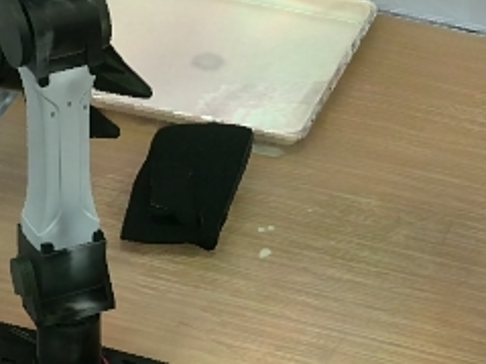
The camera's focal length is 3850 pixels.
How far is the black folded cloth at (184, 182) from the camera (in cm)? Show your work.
Actual size ≈ 10.6 cm
Edges: (140, 168), (233, 199)
Size in the image = √((233 − 140)² + (199 − 168)²) = 98 px
Distance = focal length × actual size ÷ size in the image = 3850 × 10.6 ÷ 98 = 416.4 cm
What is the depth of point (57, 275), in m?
3.683
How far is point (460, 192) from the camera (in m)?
4.059
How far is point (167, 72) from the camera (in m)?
4.239
